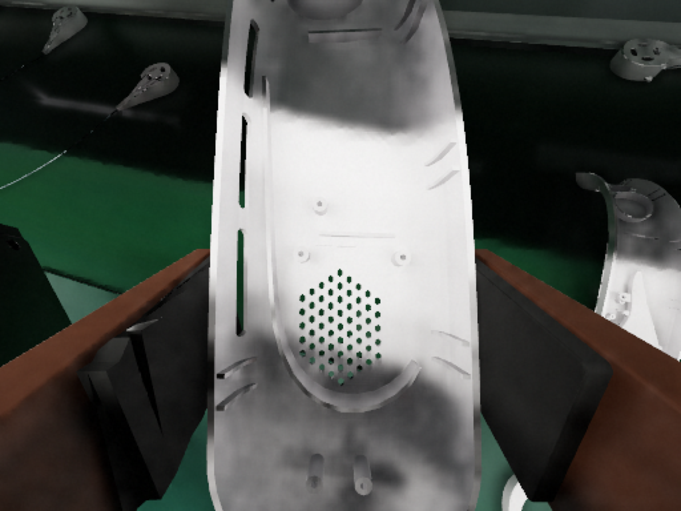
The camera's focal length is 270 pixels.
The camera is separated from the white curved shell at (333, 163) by 7.6 centimetres.
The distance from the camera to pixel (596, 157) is 27.8 centimetres.
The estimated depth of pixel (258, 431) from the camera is 6.5 centimetres.
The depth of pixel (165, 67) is 37.2 centimetres.
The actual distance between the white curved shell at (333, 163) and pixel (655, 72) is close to 43.6 centimetres.
